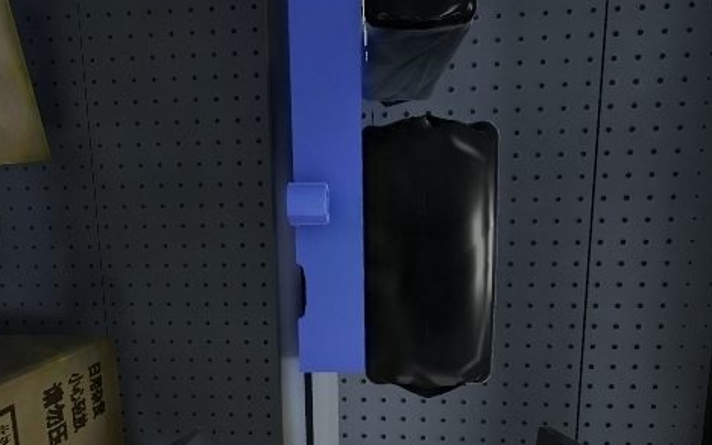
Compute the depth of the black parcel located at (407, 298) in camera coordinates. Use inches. Approximately 6.9 in.
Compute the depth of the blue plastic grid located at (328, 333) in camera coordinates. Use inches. Approximately 6.8 in.
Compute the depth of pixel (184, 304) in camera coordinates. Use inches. Approximately 19.4 in.
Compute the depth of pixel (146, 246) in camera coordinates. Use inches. Approximately 19.5 in.
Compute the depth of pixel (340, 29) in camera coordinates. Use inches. Approximately 7.0 in.
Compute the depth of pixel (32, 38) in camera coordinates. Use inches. Approximately 19.7 in.
